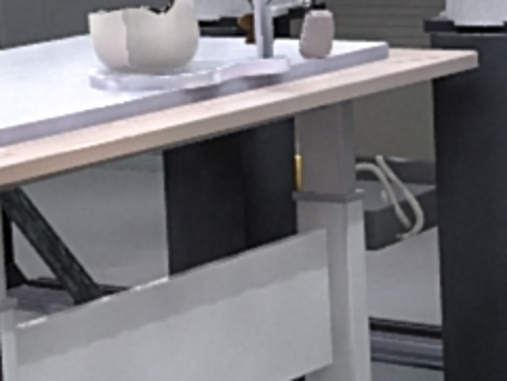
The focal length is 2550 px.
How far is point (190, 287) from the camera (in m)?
3.08
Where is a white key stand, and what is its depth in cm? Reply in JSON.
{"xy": [268, 59], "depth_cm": 304.5}
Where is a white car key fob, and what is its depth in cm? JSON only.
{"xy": [312, 49], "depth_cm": 315.1}
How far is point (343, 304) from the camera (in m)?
3.32
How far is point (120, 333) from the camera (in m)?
2.97
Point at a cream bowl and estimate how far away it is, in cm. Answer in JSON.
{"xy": [148, 36], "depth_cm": 293.1}
